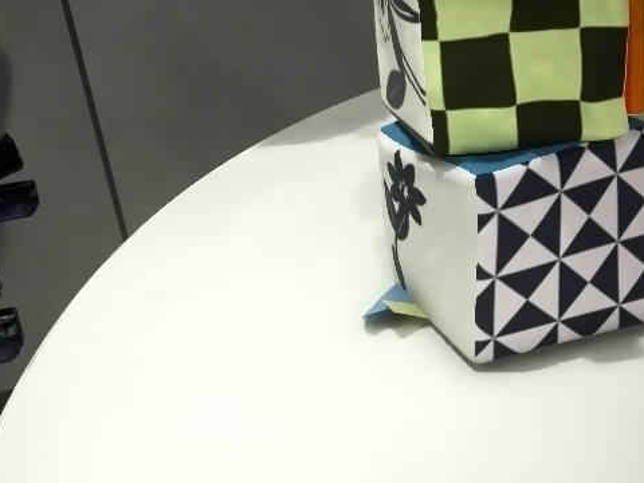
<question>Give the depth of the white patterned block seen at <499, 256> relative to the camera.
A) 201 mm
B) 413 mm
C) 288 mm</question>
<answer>C</answer>
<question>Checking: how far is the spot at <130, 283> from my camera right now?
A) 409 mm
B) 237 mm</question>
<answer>A</answer>
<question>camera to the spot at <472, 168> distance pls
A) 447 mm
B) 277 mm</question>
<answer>B</answer>
